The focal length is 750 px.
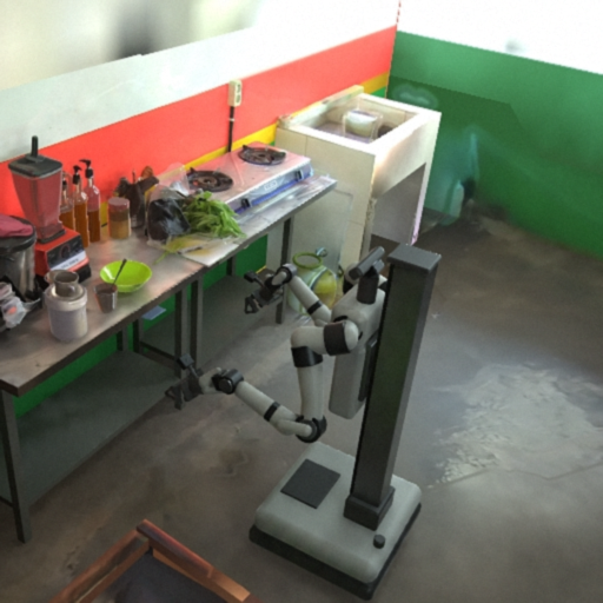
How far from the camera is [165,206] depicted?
115.45 inches

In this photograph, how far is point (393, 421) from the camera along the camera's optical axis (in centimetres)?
236.8

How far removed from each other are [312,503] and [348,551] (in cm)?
22.8

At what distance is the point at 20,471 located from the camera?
2.497m

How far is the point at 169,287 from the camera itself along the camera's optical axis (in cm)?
269.7

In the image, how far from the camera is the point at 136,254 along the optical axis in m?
2.875

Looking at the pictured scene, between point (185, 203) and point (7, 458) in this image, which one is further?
point (185, 203)

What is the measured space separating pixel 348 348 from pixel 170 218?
112.9 centimetres

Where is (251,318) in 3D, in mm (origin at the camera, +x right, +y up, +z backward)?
(-245, -84, -3682)

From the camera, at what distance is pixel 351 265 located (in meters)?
2.456

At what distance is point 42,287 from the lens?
8.552 feet

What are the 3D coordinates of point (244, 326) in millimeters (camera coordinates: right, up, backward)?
(-275, -122, -3616)

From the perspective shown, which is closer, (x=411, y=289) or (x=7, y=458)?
(x=411, y=289)

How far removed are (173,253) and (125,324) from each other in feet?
1.533

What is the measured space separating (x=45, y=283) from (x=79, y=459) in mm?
681

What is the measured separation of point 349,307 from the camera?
222.9 centimetres

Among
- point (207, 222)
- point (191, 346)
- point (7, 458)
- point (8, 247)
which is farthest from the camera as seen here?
point (191, 346)
